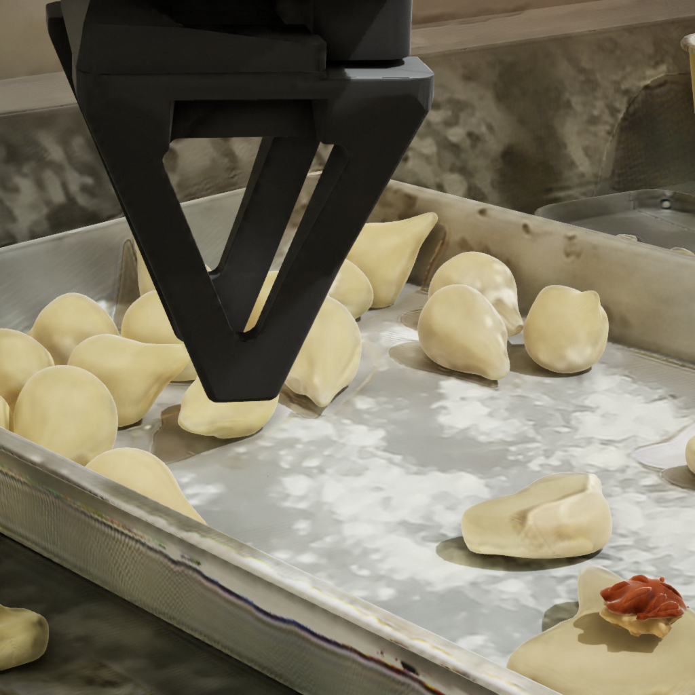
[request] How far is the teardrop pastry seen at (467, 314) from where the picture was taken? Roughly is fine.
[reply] 69 cm
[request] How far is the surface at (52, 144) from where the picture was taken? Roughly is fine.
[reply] 73 cm
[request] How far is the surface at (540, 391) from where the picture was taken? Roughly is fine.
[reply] 68 cm
